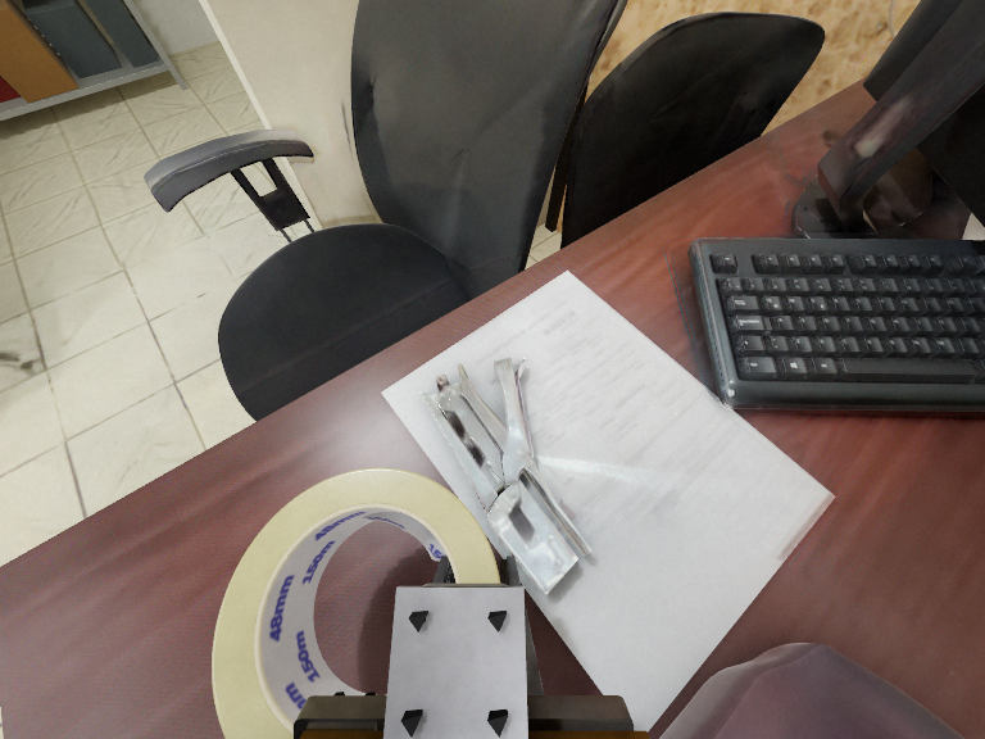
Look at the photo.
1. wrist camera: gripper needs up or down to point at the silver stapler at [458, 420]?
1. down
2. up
2
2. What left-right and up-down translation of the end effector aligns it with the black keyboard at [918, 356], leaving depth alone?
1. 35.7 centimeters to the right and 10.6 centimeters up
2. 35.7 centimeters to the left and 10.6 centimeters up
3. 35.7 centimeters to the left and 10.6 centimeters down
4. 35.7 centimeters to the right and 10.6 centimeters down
1
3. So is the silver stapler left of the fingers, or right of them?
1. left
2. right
1
